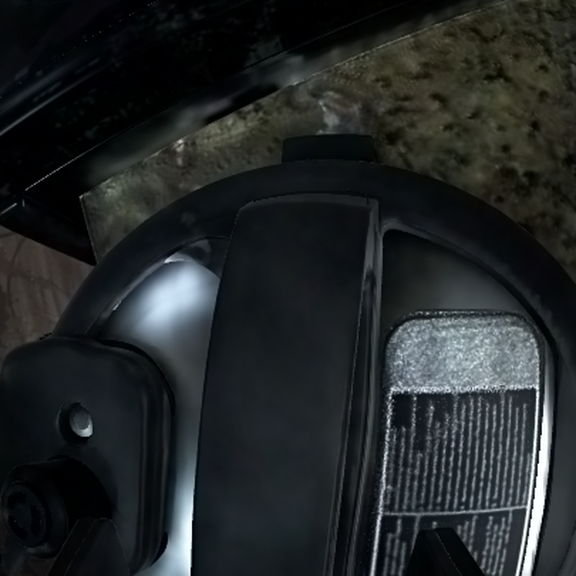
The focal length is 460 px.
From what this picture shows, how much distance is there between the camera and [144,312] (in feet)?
0.48

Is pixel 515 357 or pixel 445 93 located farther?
pixel 445 93

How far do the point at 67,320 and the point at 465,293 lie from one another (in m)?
0.14

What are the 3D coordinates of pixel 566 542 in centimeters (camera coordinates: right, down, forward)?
(8.4, 7.9, 10.7)

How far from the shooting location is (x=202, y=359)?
135 millimetres

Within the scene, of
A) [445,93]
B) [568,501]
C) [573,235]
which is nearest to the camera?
[568,501]

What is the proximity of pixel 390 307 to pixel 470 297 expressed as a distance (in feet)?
0.08

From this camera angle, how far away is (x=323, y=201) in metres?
0.12

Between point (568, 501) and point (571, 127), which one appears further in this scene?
point (571, 127)

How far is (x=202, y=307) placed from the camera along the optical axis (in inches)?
5.52

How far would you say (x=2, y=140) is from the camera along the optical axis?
0.533 ft

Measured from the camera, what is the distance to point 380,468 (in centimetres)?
12.0

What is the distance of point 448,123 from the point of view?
0.18 m

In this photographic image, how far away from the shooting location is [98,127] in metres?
0.18

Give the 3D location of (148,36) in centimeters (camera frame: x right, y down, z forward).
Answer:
(-5.4, -9.7, 15.3)

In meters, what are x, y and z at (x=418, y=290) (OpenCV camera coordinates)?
(0.038, 0.001, 0.131)

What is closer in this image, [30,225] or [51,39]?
[51,39]

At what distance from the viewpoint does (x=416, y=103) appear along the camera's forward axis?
18.9 centimetres

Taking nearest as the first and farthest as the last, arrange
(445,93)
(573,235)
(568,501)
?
1. (568,501)
2. (573,235)
3. (445,93)

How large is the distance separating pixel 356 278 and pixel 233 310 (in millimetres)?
26

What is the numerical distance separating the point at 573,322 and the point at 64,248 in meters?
0.29

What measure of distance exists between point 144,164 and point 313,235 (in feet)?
0.45
